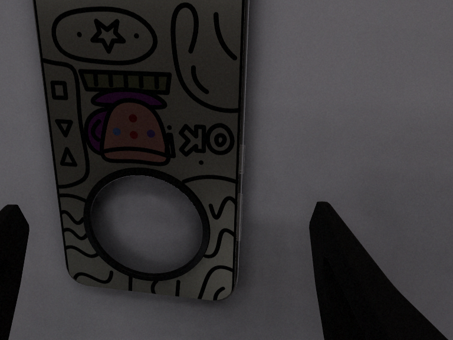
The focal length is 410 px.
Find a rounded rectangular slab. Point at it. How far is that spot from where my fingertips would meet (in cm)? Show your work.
Where the fingertips would meet: pixel (166, 214), depth ≈ 12.5 cm
Rounded rectangular slab: pixel (109, 19), depth ≈ 14.8 cm
Forward = object depth − fingertip depth = 14.8 − 12.5 = 2.3 cm
Right of the fingertips ≈ -2.3 cm
Down from the fingertips ≈ -6.5 cm
Total distance = √(forward² + right² + down²) = √(2.3² + (-2.3)² + (-6.5)²) = 7.3 cm
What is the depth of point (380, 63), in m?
0.149
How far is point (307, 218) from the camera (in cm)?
17.3
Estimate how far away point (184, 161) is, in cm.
16.1
